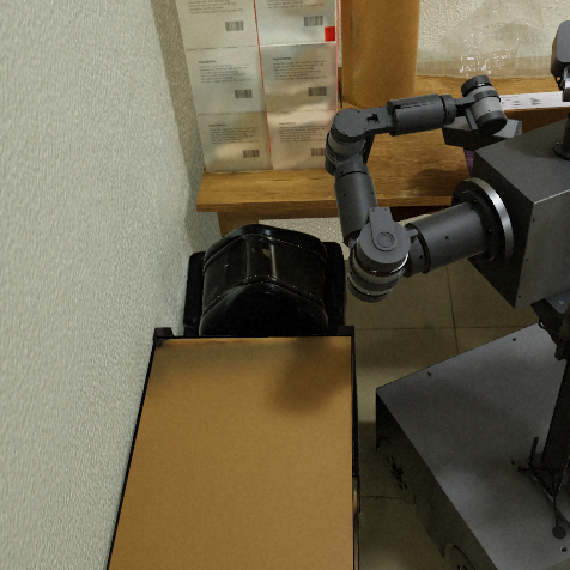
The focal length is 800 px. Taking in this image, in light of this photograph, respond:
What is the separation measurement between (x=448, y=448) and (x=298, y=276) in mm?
535

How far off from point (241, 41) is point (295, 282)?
1.736 ft

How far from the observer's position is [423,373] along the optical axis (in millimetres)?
2033

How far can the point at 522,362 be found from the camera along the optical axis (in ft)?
6.671

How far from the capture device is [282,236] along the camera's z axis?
185.1cm

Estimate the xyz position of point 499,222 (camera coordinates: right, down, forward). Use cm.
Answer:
(35.9, -10.4, 135.8)

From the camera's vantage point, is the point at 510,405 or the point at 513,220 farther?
the point at 510,405

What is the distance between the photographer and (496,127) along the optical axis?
154.6 centimetres

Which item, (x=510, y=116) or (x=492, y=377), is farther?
(x=492, y=377)

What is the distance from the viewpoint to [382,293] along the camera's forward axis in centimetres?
139.6

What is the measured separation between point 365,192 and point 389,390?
2.264 ft

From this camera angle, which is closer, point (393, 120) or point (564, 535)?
point (393, 120)

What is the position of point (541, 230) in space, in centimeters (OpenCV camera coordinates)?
(43.2, -9.1, 137.1)

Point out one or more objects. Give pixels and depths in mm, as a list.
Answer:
- brown kraft paper roll (369, 53): 2009 mm
- clear bubble wrap (504, 43): 2120 mm

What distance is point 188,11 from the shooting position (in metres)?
1.696

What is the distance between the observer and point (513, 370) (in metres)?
2.017

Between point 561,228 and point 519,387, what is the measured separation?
0.692 metres

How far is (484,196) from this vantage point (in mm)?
1378
